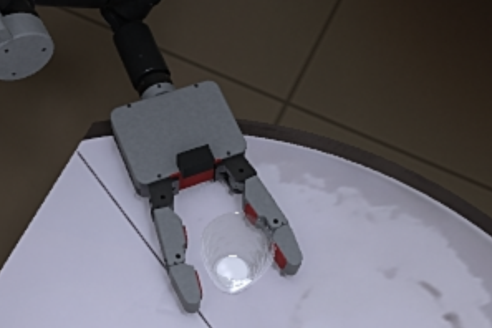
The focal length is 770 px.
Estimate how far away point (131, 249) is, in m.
0.94
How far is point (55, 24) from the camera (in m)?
2.00
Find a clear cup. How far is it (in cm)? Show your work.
Location: (227, 264)
Edges: (205, 269), (268, 228)
Size in pixels = sqrt((268 - 205)^2 + (269 - 228)^2) = 75 px
True size ≈ 8.8 cm
Depth = focal length * true size / size in pixels = 770 * 8.8 / 75 = 90.3 cm
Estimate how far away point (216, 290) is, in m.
0.93
